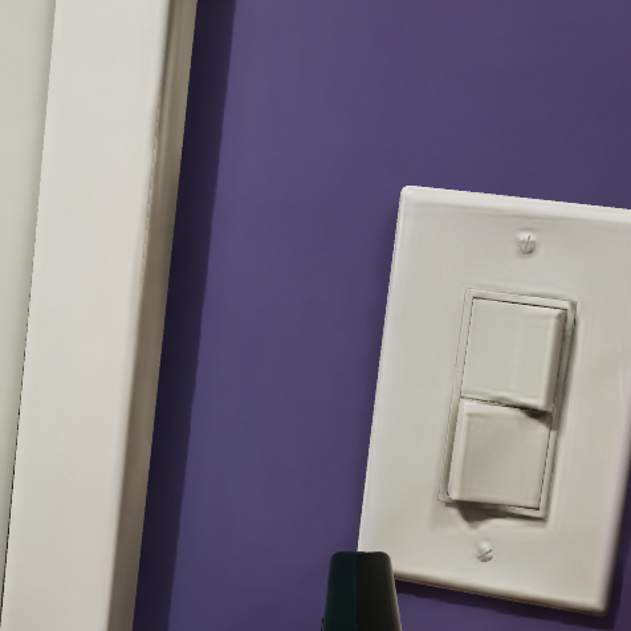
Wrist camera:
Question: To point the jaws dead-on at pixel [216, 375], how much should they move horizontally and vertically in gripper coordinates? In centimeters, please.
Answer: The gripper should go 4.9 centimeters left and 3.2 centimeters up.

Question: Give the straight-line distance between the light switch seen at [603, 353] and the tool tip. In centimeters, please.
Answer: Distance is 10.7 centimeters.

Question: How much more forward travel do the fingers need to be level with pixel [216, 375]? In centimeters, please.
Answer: About 8.9 centimeters, forward only.

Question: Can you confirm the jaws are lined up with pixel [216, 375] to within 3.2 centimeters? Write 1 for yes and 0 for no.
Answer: 0

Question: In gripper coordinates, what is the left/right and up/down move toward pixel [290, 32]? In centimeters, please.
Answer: Go 2.2 centimeters left and 14.5 centimeters up.

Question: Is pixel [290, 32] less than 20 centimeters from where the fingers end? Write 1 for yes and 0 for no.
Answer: 1

